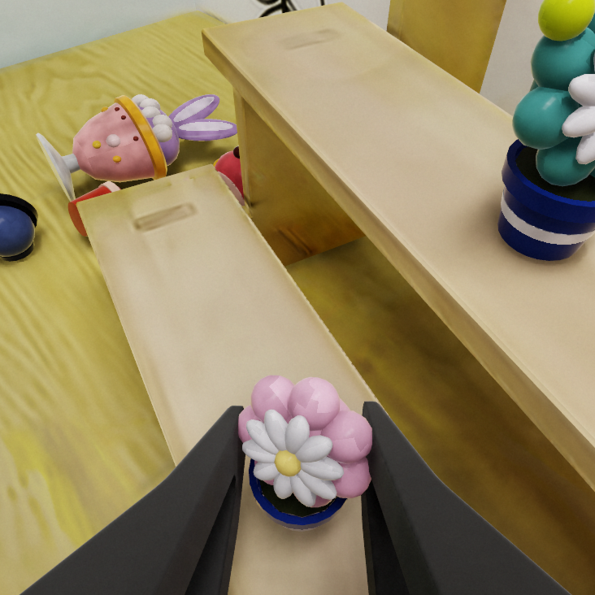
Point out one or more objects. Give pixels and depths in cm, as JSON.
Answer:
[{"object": "blue black figurine", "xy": [4, 222], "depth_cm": 24.2}, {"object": "toy", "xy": [285, 420], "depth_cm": 9.7}, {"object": "pink cup", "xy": [111, 146], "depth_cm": 26.8}]

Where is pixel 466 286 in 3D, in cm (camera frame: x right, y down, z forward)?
(3.5, -0.2, 10.4)

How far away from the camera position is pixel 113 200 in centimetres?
21.2

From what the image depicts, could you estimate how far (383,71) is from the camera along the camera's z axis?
6.51 inches

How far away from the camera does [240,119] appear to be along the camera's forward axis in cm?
18.9

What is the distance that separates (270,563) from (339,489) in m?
0.04

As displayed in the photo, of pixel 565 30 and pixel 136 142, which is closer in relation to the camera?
pixel 565 30

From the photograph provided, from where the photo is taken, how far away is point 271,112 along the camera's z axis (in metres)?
0.15

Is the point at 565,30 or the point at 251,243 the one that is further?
the point at 251,243

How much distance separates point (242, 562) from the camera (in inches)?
4.85

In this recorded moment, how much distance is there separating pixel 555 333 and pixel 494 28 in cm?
17.1

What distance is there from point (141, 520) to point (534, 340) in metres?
0.07

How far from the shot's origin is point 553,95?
0.275 feet

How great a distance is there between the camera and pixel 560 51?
80 mm

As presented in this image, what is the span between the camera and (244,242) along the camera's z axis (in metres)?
0.20

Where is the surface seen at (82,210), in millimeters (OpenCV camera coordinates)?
(-88, -36, 208)

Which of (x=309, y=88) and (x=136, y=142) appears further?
(x=136, y=142)

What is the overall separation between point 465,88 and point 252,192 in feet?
0.30
